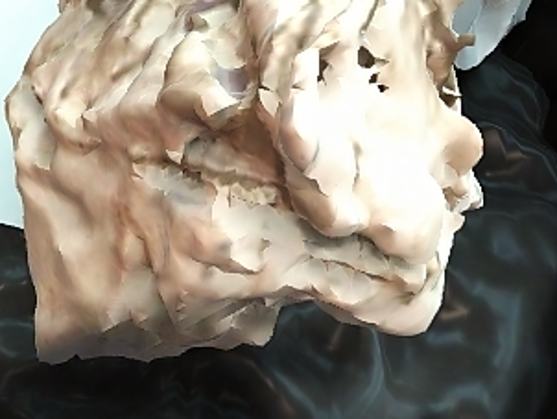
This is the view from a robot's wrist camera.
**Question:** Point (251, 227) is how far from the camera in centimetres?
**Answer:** 13.6

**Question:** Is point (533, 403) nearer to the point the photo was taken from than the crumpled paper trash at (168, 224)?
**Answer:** No.

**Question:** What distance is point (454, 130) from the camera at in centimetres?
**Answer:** 14.9

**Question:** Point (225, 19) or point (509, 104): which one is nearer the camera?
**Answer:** point (225, 19)

